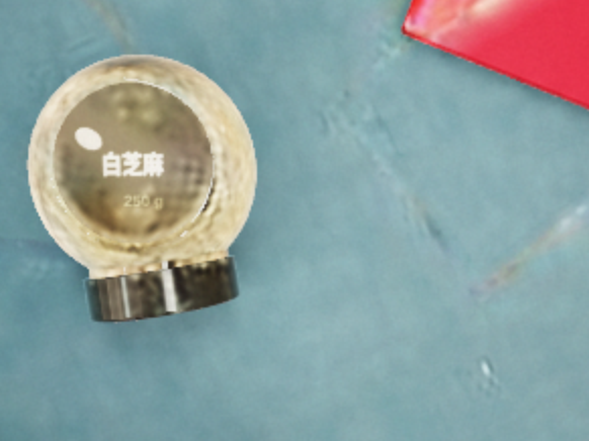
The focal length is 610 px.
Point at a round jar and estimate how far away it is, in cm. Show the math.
Location: (98, 183)
Opposite edges: (28, 181), (252, 143)
Span in the image = √((252 − 28)² + (181 − 143)²) = 227 px
True span ≈ 8.7 cm
Distance from the camera = focal length × true span / span in the image = 610 × 8.7 / 227 = 23.4 cm
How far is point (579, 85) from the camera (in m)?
0.292
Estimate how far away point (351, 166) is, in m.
0.297
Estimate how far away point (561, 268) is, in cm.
30.8
